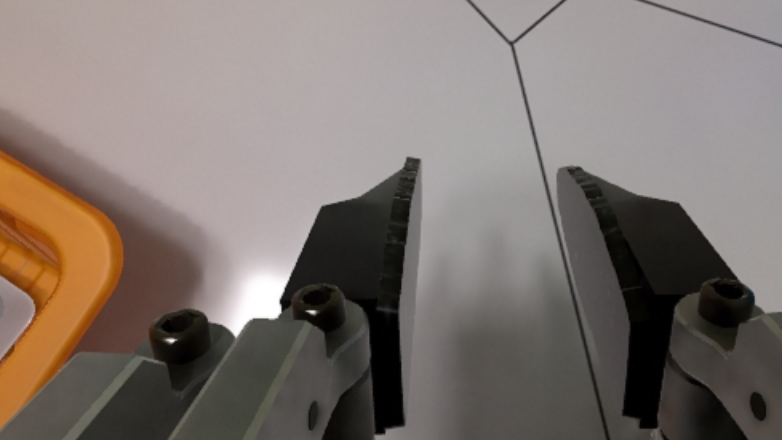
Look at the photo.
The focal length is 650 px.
[request] What is the remaining forward travel for the fingers to reach point (80,312)? (Unit: centimetres)
[reply] Measured along the approach axis, the fingertips are short of point (80,312) by 2.0 cm.
[request] Sideways adjustment for point (80,312)? (Unit: centimetres)
[reply] The left/right displacement of point (80,312) relative to the tool tip is 10.3 cm left.
[request] Tell me whether point (80,312) is above or below the gripper axis in the wrist view, and how far. (Unit: centimetres)
[reply] Looking through the wrist camera, the vertical separation between the gripper's forward line and point (80,312) is 4.4 cm down.
